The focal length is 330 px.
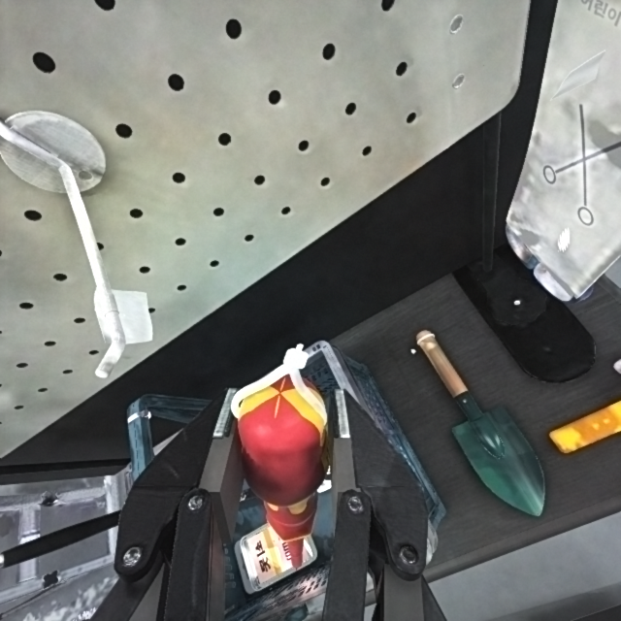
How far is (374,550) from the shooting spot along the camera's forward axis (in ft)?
0.30

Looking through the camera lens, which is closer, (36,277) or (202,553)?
(202,553)

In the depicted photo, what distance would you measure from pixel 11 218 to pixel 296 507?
0.17 meters

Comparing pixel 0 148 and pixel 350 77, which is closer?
pixel 0 148

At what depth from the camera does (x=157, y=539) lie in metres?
0.07

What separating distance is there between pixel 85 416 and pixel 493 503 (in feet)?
1.58

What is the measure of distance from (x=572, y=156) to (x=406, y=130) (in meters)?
0.09

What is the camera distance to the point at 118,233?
6.64 inches

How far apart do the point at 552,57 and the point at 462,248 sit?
298mm

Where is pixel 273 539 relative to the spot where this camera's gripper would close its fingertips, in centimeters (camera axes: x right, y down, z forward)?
(-4.0, 25.5, 29.9)

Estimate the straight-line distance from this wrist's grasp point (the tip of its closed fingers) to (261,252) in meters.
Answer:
0.13

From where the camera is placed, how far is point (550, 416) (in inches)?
13.95

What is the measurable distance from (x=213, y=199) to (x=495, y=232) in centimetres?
35.1

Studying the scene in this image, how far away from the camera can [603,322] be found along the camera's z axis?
0.36 meters

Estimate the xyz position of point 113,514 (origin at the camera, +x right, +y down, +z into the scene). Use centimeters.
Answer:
(-22.9, 23.7, 37.8)

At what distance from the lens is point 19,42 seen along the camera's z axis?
10.2 centimetres

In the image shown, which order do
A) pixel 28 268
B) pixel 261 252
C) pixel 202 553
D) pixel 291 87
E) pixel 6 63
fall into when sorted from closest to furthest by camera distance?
pixel 202 553 < pixel 6 63 < pixel 291 87 < pixel 28 268 < pixel 261 252

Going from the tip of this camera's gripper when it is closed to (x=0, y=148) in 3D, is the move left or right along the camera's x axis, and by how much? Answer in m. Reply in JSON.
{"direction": "left", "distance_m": 0.107}

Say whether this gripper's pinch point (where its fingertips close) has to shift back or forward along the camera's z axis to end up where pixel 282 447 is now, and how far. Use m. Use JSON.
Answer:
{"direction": "back", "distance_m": 0.034}

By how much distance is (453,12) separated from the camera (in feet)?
0.48

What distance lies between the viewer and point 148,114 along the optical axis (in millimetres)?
131

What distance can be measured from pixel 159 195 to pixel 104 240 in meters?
0.04

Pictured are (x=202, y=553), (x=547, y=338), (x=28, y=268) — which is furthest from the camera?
(x=547, y=338)

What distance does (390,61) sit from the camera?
0.15 metres

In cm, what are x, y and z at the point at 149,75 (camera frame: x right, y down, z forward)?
(-6.0, -8.8, 12.2)

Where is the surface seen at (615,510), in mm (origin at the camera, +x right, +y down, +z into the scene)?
(291, 191, 311)
